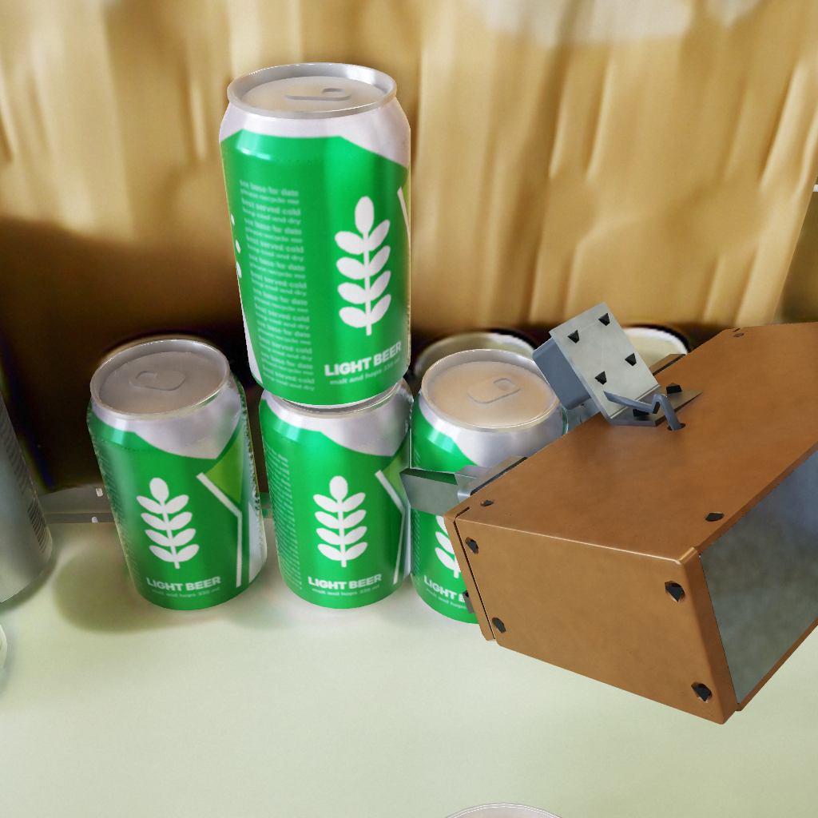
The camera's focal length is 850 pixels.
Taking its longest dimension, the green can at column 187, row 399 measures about 4.6 in.
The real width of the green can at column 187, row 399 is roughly 2.4 in.
